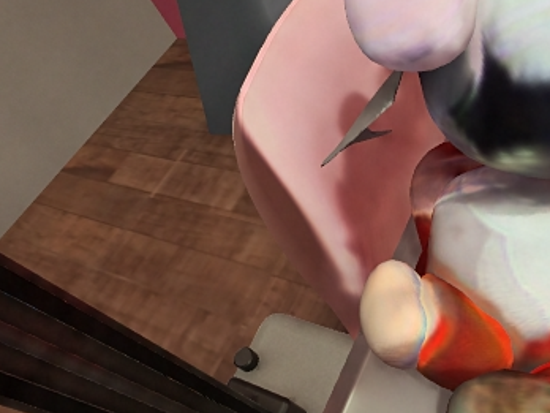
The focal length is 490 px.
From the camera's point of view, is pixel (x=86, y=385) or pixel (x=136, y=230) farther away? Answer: pixel (x=136, y=230)
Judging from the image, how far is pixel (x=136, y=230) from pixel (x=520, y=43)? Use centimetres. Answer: 162
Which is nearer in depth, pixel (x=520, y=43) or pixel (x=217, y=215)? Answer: pixel (x=520, y=43)
